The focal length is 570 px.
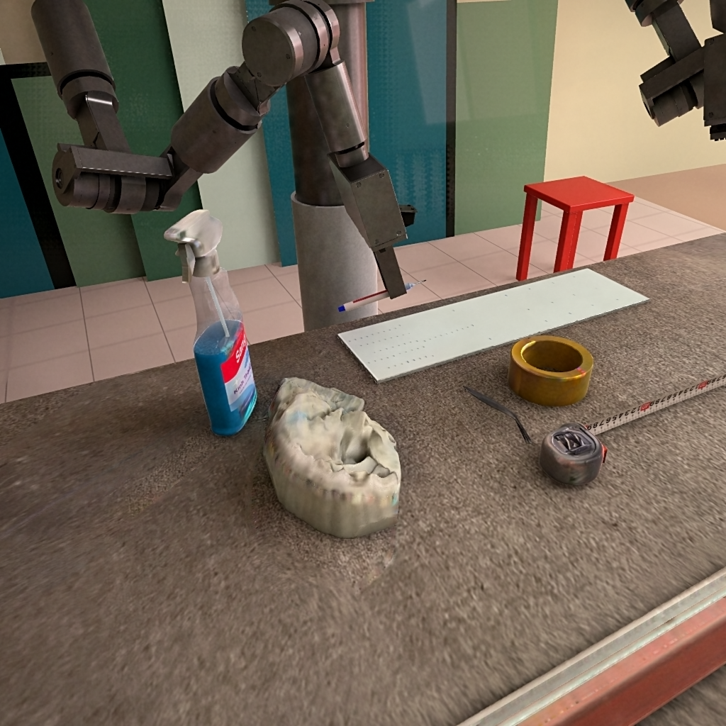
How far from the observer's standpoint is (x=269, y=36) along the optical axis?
0.533 m

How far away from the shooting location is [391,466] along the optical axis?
0.605 meters

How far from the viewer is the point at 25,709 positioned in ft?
1.452

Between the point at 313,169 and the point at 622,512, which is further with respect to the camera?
the point at 313,169

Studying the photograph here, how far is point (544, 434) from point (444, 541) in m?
0.208

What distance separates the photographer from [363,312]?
1.142 m

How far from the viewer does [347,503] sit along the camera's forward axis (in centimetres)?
55.6

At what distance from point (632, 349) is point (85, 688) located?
77.6 centimetres

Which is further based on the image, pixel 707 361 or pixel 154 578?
pixel 707 361

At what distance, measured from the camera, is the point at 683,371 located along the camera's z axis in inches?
31.11

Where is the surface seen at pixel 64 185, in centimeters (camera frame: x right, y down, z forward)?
(-35.6, -21.2, 68.6)

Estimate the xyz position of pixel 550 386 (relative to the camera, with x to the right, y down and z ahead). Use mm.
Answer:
(234, 30, 717)

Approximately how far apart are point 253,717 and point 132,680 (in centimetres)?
10.6

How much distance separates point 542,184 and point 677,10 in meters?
1.740

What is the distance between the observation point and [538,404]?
73.7 centimetres

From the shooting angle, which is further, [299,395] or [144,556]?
[299,395]

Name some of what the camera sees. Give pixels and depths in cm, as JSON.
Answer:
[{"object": "yellow roll", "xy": [556, 383], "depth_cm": 71.2}, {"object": "white board", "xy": [485, 318], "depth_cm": 91.8}, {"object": "blue spray bottle", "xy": [216, 295], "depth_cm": 62.1}, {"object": "crumpled rag", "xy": [349, 490], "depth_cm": 55.7}]

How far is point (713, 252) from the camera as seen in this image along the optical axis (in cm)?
112.1
